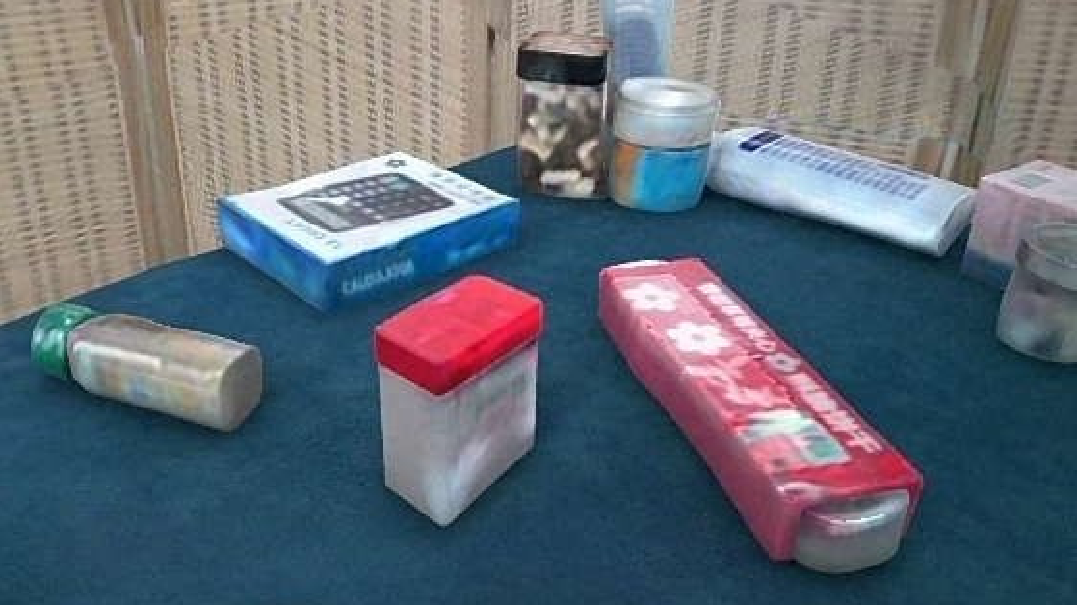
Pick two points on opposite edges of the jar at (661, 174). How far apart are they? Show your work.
True size ~ 6.6 cm
Edges: (608, 172), (705, 177)
Size in the image = sqrt((705 - 608)**2 + (177 - 172)**2) = 97 px
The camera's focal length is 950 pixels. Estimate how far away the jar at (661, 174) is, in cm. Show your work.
Distance = focal length * true size / size in the image = 950 * 6.6 / 97 = 64.6 cm
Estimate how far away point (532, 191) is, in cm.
69.3
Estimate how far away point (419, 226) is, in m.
0.56
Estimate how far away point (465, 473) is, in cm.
37.9
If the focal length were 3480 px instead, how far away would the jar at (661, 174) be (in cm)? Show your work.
Distance = focal length * true size / size in the image = 3480 * 6.6 / 97 = 236.8 cm
